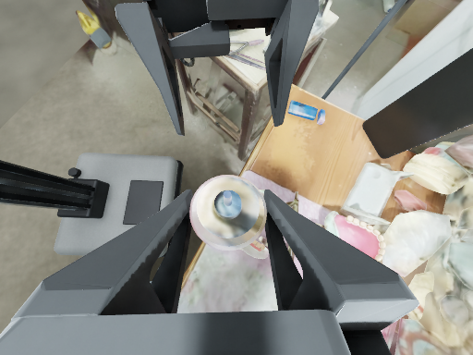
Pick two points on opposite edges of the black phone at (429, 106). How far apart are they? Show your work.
Actual size ≈ 7.5 cm
Edges: (415, 86), (447, 133)
Size in pixels = √((447 - 415)² + (133 - 86)²) = 57 px
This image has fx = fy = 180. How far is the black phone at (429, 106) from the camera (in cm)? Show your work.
Distance from the camera = focal length × actual size / size in pixels = 180 × 7.5 / 57 = 23.7 cm
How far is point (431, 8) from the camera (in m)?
1.153
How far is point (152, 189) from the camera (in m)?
0.823
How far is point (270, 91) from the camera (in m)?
0.164
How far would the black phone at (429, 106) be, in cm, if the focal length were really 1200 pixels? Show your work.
Distance from the camera = focal length × actual size / size in pixels = 1200 × 7.5 / 57 = 157.9 cm
